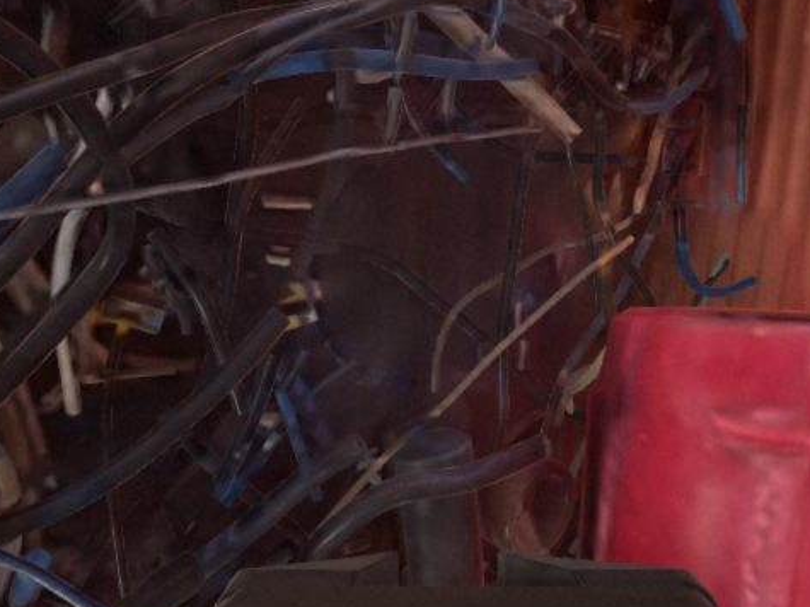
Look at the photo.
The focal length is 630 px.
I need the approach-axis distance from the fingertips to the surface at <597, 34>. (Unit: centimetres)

1.6 centimetres

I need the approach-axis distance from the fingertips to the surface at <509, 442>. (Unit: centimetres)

5.1 centimetres

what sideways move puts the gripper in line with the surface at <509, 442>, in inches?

right 0.9 inches

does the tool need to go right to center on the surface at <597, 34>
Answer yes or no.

yes

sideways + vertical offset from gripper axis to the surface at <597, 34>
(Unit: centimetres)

right 4.3 centimetres, up 14.6 centimetres

